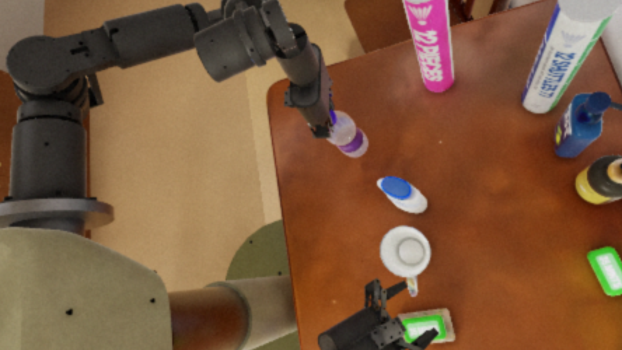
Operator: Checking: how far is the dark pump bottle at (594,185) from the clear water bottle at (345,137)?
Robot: 43.8cm
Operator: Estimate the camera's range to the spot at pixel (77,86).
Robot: 60.4cm
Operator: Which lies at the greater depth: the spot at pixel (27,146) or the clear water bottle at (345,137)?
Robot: The clear water bottle at (345,137)
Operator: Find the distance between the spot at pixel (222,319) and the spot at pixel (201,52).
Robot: 54.0cm
